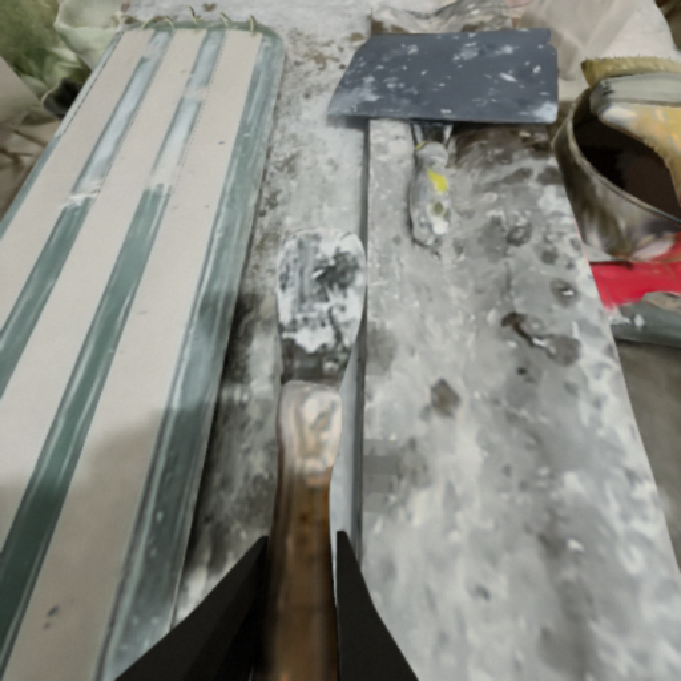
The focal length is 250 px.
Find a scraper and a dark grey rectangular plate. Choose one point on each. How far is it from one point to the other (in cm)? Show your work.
Scraper: pixel (424, 209), depth ≈ 19.2 cm
Dark grey rectangular plate: pixel (492, 76), depth ≈ 24.6 cm
Offset in the image plane ≈ 18.2 cm
Depth offset = 24.6 - 19.2 = 5.4 cm
Distance = sqrt(offset in the image plane^2 + depth offset^2) = sqrt(18.2^2 + 5.4^2) = 19.0 cm
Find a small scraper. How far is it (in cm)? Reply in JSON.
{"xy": [305, 294], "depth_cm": 11.4}
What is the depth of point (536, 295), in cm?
17.5
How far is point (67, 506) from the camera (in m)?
0.14
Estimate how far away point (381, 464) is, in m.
0.15
